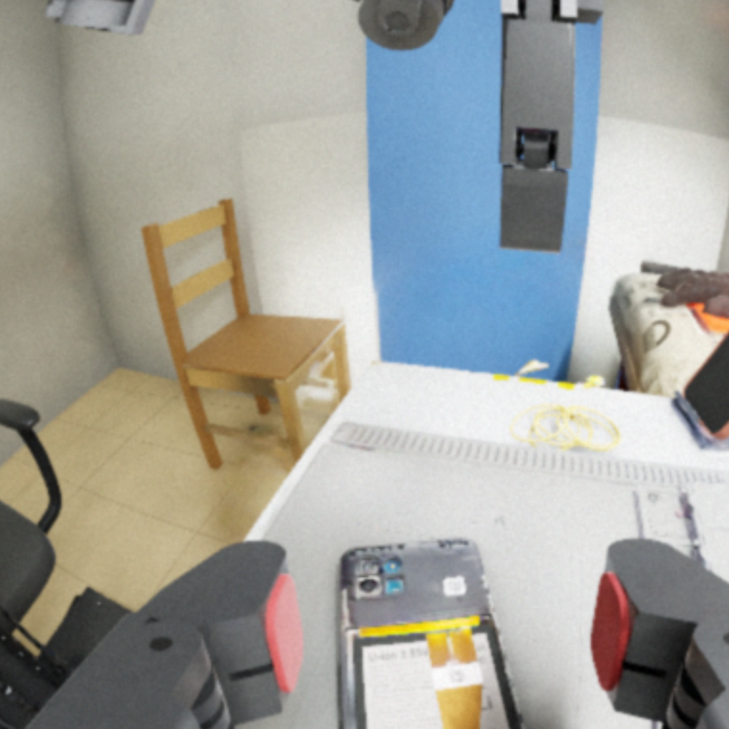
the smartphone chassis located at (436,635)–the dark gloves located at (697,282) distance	0.602 m
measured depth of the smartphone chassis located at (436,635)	0.176 m
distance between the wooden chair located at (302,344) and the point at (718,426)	1.266 m
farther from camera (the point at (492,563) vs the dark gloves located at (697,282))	The dark gloves located at (697,282)
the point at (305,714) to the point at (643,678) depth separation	0.071 m
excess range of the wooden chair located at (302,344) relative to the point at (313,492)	1.155 m
